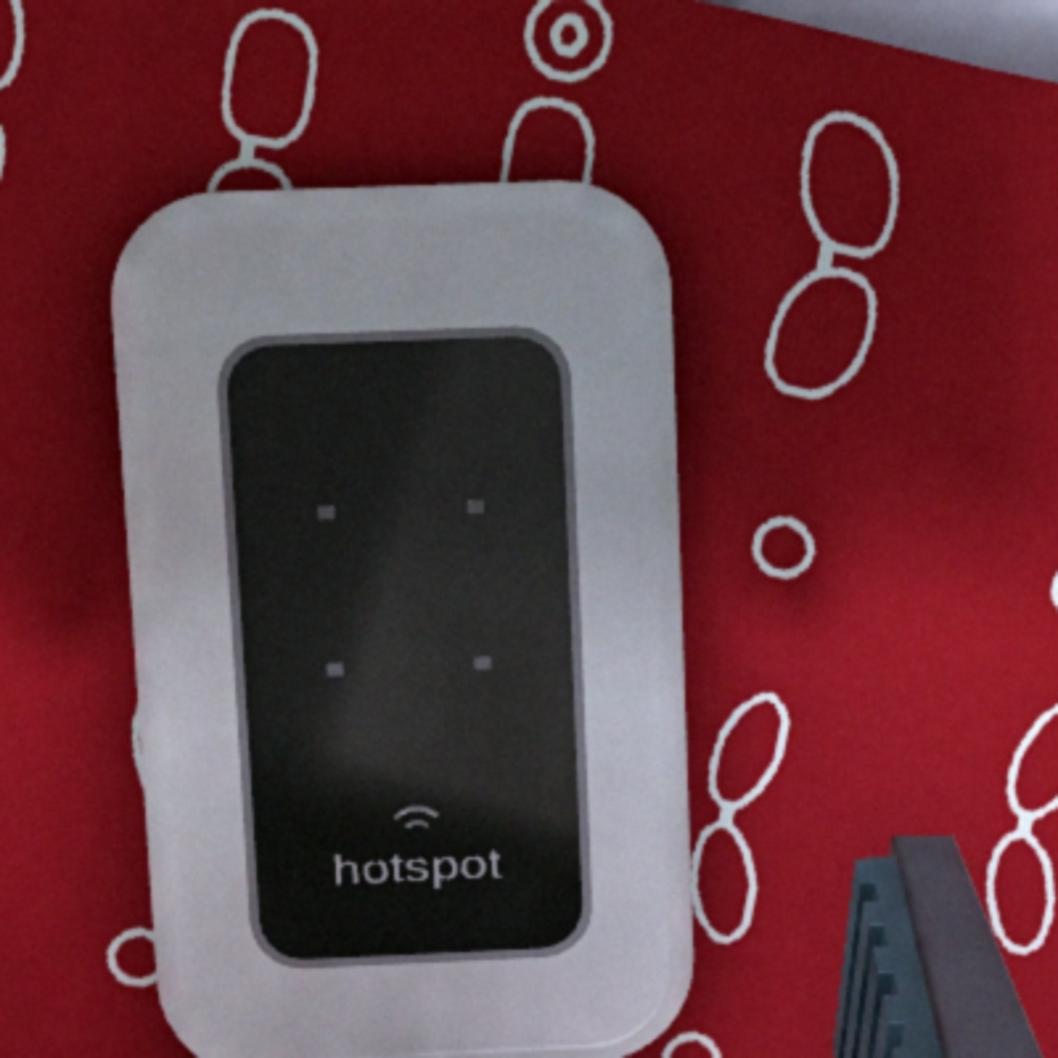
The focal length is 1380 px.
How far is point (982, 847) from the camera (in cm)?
15.7
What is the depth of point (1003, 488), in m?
0.154
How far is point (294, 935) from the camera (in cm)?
14.3
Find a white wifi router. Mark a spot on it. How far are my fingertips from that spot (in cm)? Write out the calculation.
Where the fingertips would meet: pixel (411, 883), depth ≈ 11.8 cm
White wifi router: pixel (358, 884), depth ≈ 14.3 cm
Forward = object depth − fingertip depth = 14.3 − 11.8 = 2.5 cm
Right of the fingertips ≈ -0.9 cm
Down from the fingertips ≈ 0.6 cm
Total distance = √(forward² + right² + down²) = √(2.5² + (-0.9)² + 0.6²) = 2.7 cm
